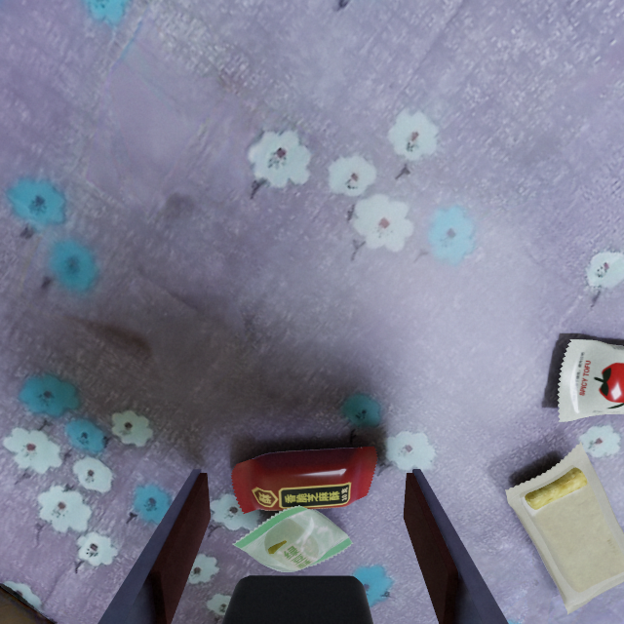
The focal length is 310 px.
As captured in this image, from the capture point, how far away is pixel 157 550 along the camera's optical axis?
96 mm

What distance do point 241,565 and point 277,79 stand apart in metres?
0.24

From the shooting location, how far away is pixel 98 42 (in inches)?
4.76

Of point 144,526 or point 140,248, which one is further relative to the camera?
point 144,526

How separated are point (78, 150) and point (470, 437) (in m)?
0.22

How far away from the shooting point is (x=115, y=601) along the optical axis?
82 millimetres

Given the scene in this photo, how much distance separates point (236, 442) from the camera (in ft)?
0.51

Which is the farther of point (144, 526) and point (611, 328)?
point (144, 526)

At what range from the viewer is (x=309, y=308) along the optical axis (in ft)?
0.47

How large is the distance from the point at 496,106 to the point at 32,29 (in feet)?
0.61

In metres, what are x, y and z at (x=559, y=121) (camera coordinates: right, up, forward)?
(0.101, 0.078, 0.126)

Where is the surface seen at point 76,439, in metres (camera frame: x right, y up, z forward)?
(-0.119, -0.064, 0.155)

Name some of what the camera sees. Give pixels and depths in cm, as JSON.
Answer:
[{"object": "red candy packet", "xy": [331, 471], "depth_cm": 14.1}, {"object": "beige packet", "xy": [594, 545], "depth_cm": 14.9}]

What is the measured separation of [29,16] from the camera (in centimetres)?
11.9

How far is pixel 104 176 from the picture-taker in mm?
131

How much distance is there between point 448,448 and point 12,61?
0.840ft

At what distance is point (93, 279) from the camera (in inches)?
5.49
